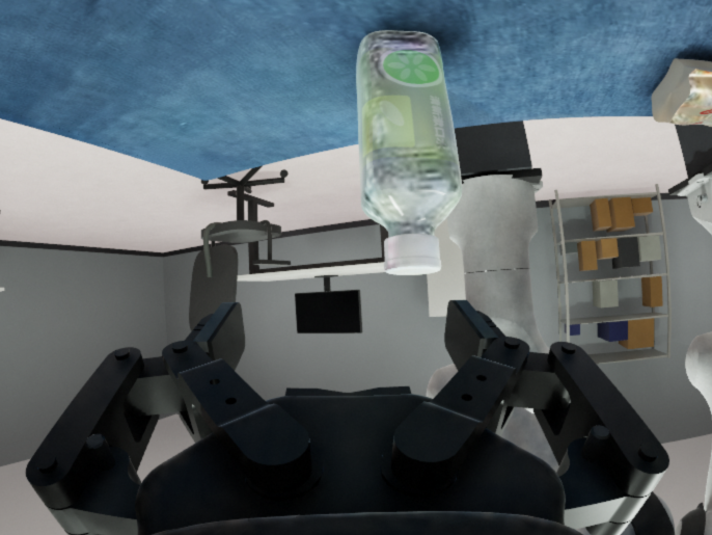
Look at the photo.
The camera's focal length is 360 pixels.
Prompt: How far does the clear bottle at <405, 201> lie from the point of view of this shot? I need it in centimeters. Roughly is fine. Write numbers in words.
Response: Eighteen centimetres.

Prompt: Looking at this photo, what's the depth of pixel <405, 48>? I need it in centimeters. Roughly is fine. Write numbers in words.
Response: Nineteen centimetres.

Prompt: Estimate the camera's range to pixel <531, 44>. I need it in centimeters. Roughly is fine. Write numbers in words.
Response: Twenty centimetres.

